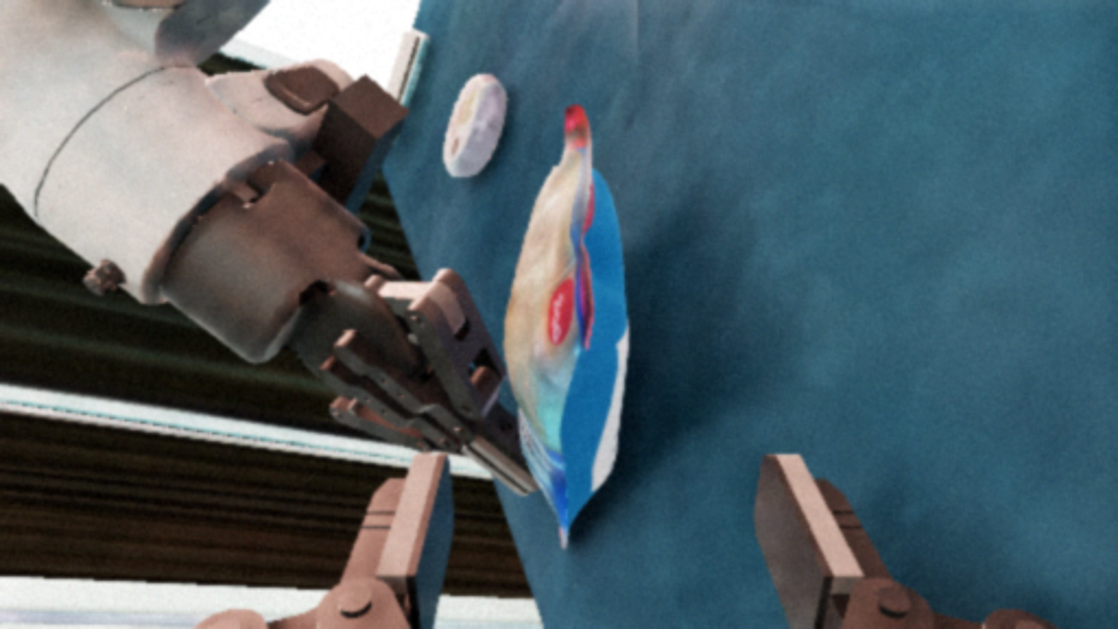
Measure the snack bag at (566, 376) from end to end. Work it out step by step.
True span ≈ 16.9 cm
Opposite edges: (566, 107), (566, 541)
Span in pixels = 541 - 107 = 434 px
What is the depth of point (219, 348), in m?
1.019
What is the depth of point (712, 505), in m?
0.239
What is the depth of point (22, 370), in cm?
90.9
